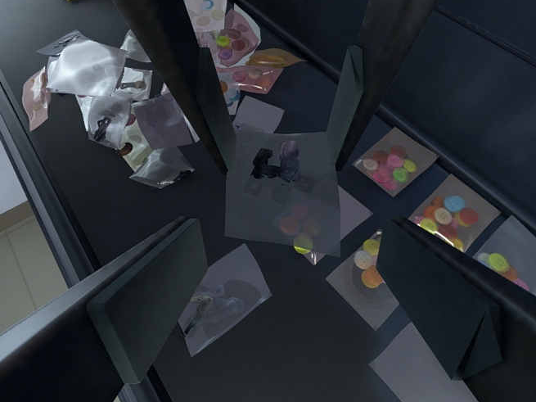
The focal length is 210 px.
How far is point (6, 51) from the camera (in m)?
0.251
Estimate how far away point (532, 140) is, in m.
0.155
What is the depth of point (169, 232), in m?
0.062
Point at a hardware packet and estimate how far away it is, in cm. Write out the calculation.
Pixel: (261, 192)
Edges: (225, 191), (338, 194)
Span in pixels = sqrt((338 - 225)**2 + (194 - 191)**2) = 113 px
Actual span ~ 5.1 cm
Depth = focal length * actual span / span in pixels = 210 * 5.1 / 113 = 9.5 cm
